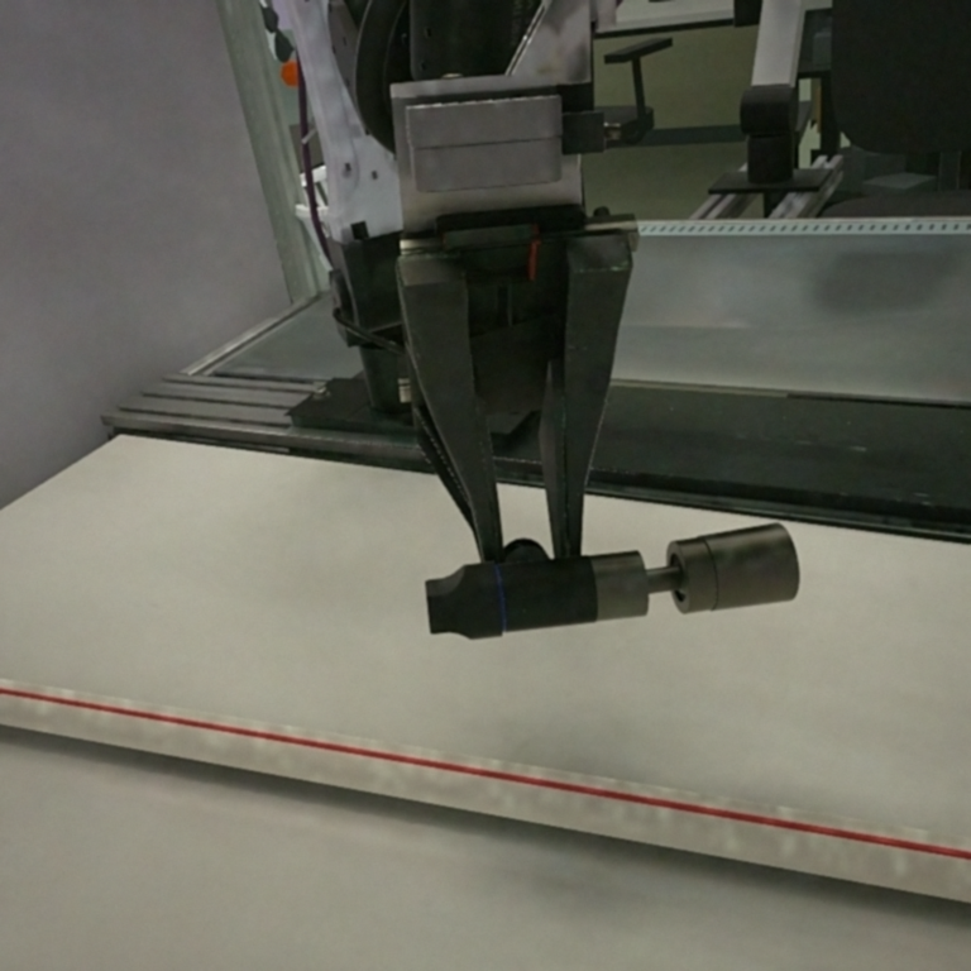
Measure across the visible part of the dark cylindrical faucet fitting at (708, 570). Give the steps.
Physical span ~ 7.1 cm
Endpoints: (596, 586), (797, 559)
Span in the image = sqrt((797 - 596)**2 + (586 - 559)**2) = 203 px
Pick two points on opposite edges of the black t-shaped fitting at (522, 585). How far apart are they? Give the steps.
Physical span ~ 5.8 cm
Endpoints: (426, 600), (594, 574)
Span in the image = sqrt((594 - 426)**2 + (600 - 574)**2) = 170 px
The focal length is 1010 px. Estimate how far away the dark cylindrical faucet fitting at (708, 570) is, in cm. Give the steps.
Distance = focal length * physical span / span in the image = 1010 * 7.1 / 203 = 35.3 cm
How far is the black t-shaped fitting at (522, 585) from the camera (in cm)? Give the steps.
Distance = focal length * physical span / span in the image = 1010 * 5.8 / 170 = 34.5 cm
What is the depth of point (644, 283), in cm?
96.1
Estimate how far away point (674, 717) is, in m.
0.459
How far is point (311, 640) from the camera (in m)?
0.552
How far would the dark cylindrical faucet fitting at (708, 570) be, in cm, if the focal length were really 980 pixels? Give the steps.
Distance = focal length * physical span / span in the image = 980 * 7.1 / 203 = 34.3 cm
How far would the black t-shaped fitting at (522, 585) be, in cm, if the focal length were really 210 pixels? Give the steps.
Distance = focal length * physical span / span in the image = 210 * 5.8 / 170 = 7.2 cm
